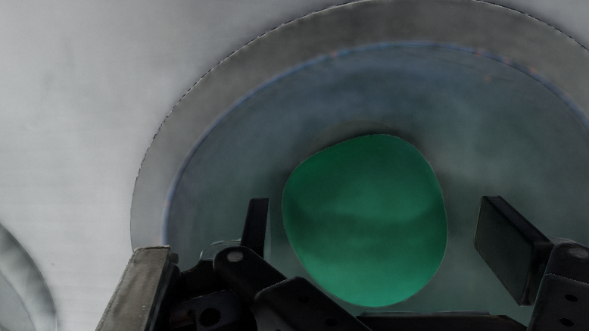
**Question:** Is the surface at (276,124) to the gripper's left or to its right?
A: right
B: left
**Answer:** B

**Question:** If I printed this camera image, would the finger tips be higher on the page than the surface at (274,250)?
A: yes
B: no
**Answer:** A

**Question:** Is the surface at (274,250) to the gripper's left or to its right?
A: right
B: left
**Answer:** B

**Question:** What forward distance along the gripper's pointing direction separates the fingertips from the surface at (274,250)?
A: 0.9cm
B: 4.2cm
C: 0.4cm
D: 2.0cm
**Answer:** D

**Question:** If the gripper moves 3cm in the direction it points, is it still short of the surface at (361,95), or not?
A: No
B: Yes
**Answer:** A

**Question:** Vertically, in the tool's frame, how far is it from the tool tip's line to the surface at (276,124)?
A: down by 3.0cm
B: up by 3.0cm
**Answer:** B

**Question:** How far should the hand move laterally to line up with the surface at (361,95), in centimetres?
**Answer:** left by 0.2cm

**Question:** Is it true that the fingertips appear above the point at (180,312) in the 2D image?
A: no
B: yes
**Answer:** B

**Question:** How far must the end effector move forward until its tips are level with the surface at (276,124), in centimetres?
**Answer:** 1.5cm

